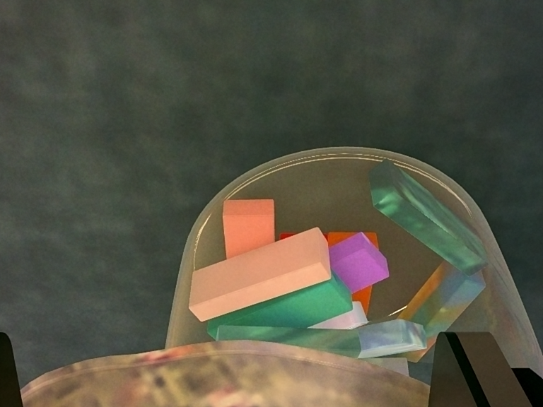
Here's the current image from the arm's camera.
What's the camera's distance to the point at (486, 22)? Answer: approximately 0.157 m
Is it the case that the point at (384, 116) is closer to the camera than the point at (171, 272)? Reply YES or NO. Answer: YES
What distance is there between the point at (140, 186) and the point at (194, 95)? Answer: approximately 0.036 m
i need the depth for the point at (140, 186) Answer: approximately 0.190 m
